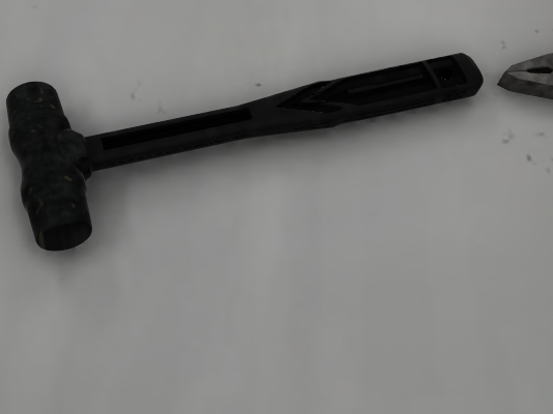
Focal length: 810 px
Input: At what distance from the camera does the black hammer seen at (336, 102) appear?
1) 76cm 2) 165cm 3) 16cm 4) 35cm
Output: 4
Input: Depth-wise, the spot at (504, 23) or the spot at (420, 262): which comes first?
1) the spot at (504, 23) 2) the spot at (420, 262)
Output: 2
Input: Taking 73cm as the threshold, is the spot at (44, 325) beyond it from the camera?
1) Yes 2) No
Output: 2
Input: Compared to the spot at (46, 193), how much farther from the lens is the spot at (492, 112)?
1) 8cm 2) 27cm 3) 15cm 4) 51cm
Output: 1
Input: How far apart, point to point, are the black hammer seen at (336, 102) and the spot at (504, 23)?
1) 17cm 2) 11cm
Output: 2
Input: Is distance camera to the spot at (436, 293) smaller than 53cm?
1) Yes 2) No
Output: 1
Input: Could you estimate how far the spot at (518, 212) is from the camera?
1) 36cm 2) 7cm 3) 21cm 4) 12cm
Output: 1
